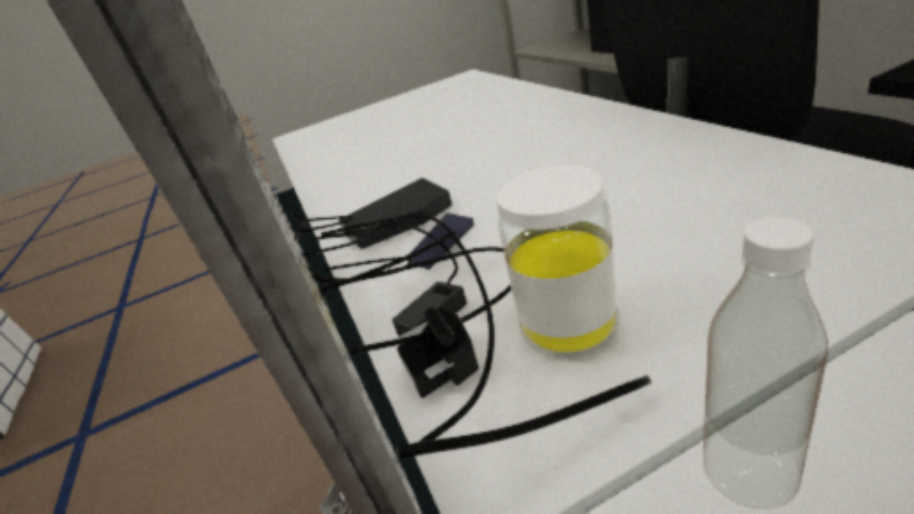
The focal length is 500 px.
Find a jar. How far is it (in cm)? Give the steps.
Pixel: (548, 282)
Edges: (549, 166), (566, 358)
Size in pixels = √((566 − 549)² + (358 − 166)²) = 193 px
True size ≈ 19.0 cm
Depth = focal length × true size / size in pixels = 500 × 19.0 / 193 = 49.2 cm
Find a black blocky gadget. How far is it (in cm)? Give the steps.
Pixel: (456, 341)
Edges: (403, 367), (469, 334)
Size in pixels = √((469 − 403)² + (367 − 334)²) = 74 px
True size ≈ 7.6 cm
Depth = focal length × true size / size in pixels = 500 × 7.6 / 74 = 51.4 cm
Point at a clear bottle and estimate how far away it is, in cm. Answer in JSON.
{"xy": [768, 422], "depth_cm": 29.7}
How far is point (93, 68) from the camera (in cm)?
14.5
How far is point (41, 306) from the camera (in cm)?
71.5
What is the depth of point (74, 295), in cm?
72.0
